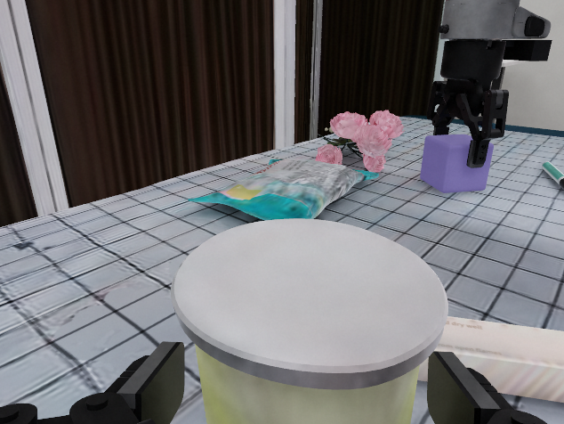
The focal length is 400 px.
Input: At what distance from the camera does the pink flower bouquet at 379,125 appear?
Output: About 62.1 cm.
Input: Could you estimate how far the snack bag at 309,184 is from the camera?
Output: About 48.7 cm.
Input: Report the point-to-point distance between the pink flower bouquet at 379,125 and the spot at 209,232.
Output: About 32.8 cm.
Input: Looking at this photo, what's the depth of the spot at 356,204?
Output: About 53.4 cm.
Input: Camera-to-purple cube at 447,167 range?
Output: About 55.1 cm.
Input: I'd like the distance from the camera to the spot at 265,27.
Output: About 82.9 cm.
